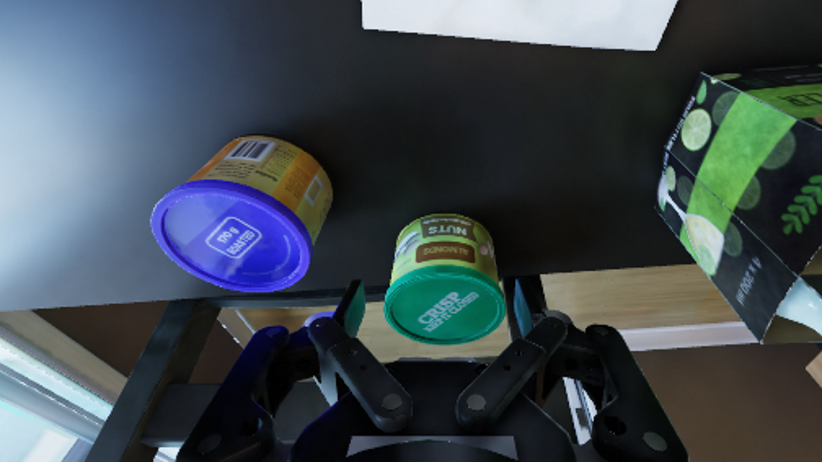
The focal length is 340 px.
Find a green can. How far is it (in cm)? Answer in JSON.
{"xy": [472, 244], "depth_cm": 24.6}
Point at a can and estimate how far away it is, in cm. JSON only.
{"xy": [279, 175], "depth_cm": 20.3}
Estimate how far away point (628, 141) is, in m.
0.232
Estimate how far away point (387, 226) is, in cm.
27.8
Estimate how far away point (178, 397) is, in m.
0.314
